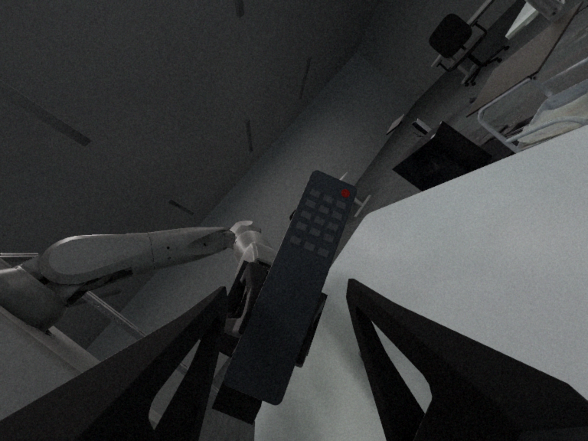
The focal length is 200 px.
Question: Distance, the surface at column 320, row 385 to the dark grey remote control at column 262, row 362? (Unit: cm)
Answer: 34.5

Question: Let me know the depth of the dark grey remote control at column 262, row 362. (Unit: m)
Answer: 0.122

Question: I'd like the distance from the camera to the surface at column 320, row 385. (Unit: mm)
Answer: 376

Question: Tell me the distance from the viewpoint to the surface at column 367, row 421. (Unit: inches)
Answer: 10.0

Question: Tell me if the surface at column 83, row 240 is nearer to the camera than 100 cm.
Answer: yes

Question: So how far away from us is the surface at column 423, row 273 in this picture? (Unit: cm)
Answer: 34.4

